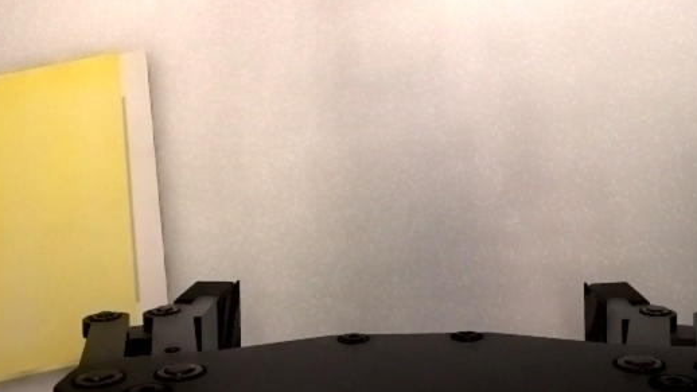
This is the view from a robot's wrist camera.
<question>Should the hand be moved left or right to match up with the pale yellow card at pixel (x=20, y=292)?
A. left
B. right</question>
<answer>A</answer>
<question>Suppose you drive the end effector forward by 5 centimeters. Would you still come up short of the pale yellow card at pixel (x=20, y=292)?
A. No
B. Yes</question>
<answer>A</answer>
